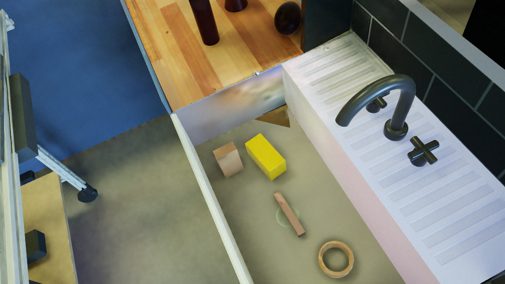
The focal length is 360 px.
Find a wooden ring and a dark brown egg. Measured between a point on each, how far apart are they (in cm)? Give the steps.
Wooden ring: pixel (346, 271), depth ≈ 41.7 cm
Dark brown egg: pixel (291, 15), depth ≈ 49.5 cm
Difference in the image plane ≈ 33.1 cm
Depth difference = 49.5 - 41.7 = 7.8 cm
Straight-line distance = sqrt(difference in the image plane^2 + depth difference^2) = sqrt(33.1^2 + 7.8^2) = 34.0 cm
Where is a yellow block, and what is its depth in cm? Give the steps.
Pixel: (277, 165)
Opposite edges: (251, 139), (281, 174)
Size in the image = sqrt((281 - 251)^2 + (174 - 139)^2) = 46 px
Physical size ≈ 6.5 cm
Distance from the camera = focal length * physical size / size in the image = 360 * 6.5 / 46 = 50.9 cm
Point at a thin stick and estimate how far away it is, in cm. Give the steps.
Pixel: (296, 227)
Opposite edges: (275, 192), (302, 235)
Size in the image = sqrt((302 - 275)^2 + (235 - 192)^2) = 51 px
Physical size ≈ 6.7 cm
Distance from the camera = focal length * physical size / size in the image = 360 * 6.7 / 51 = 47.3 cm
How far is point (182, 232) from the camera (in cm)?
96.1
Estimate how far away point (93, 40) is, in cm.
86.3
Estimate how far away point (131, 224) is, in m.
0.995
